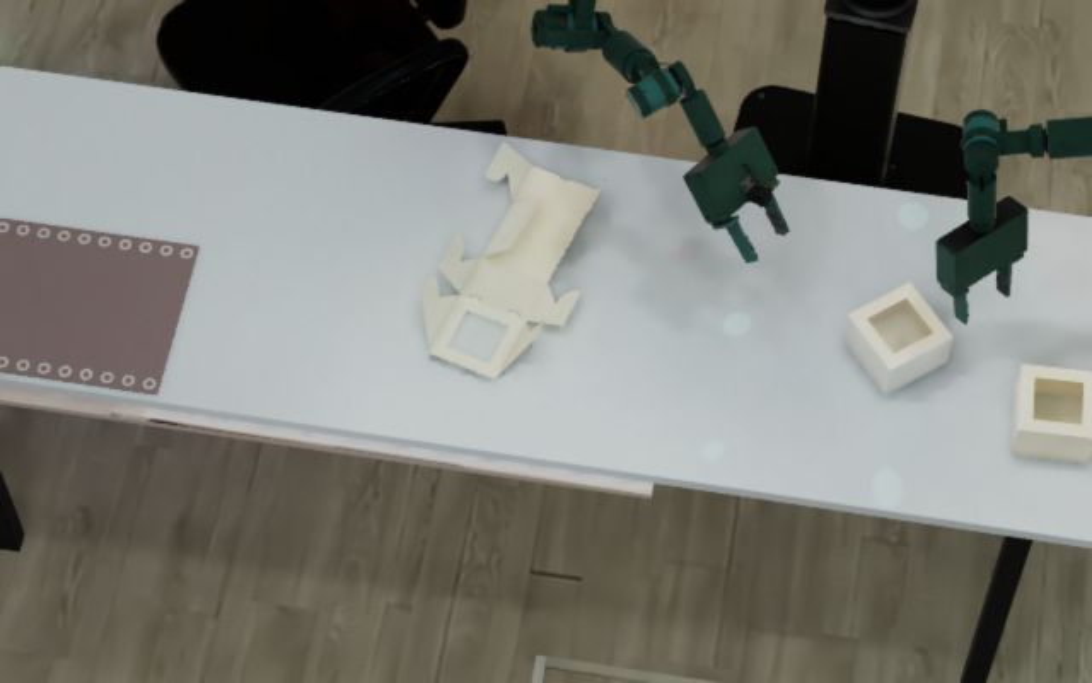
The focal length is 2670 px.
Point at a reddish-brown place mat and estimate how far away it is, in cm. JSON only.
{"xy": [84, 320], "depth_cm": 438.7}
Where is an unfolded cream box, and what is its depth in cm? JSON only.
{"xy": [528, 272], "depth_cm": 442.6}
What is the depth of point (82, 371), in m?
4.336
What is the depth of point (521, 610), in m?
5.020
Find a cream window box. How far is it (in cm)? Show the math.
Position in the image: (906, 337)
Edge pixels: (858, 359), (936, 317)
Apparent span = sqrt((936 - 858)^2 + (359 - 317)^2) = 89 px
True span: about 14.4 cm
Distance = focal length * true span / apparent span = 2670 * 14.4 / 89 = 432.0 cm
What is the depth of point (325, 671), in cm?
495.8
